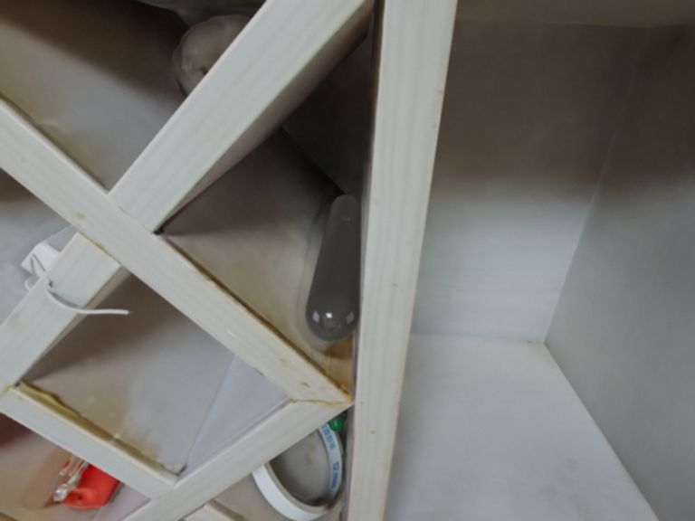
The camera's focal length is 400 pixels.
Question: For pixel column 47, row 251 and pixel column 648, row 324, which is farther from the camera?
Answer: pixel column 648, row 324

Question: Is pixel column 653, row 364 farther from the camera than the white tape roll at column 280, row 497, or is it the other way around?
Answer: pixel column 653, row 364

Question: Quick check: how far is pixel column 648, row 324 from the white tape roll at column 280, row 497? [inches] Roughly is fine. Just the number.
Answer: 12

